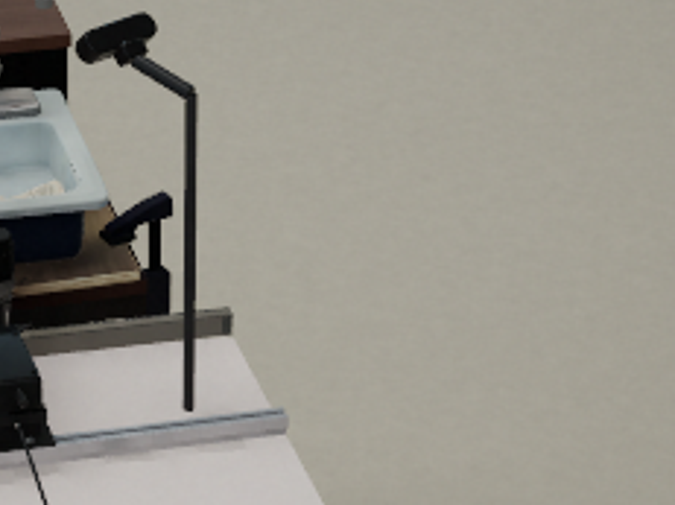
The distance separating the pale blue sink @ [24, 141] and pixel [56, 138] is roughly 0.05 m.
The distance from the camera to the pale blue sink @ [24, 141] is 4.56 m.
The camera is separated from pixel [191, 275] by 4.20 m.
